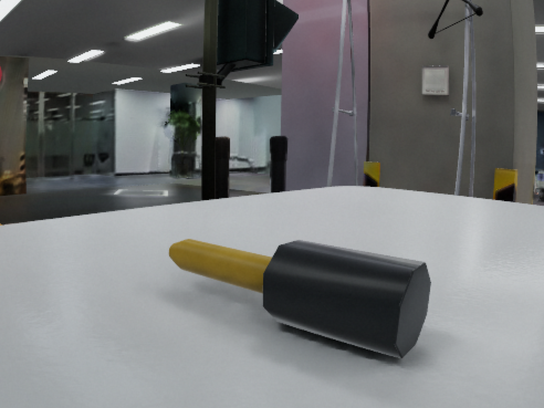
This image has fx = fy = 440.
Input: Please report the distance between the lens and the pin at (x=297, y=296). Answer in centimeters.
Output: 7.7 cm
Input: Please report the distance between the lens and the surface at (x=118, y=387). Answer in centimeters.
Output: 6.0 cm
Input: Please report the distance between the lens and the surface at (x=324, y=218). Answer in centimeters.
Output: 21.7 cm
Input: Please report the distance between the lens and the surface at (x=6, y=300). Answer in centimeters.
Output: 9.0 cm
